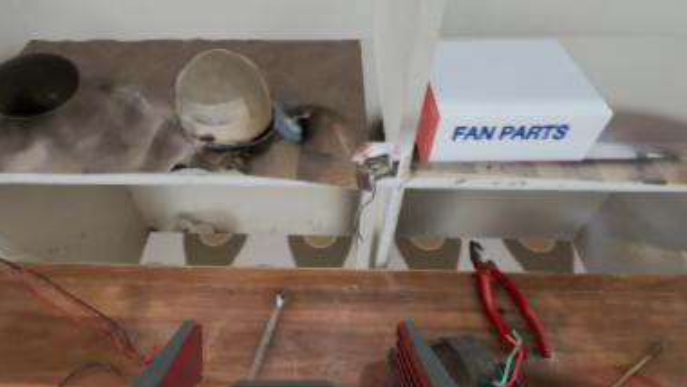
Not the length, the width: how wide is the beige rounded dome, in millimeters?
108mm
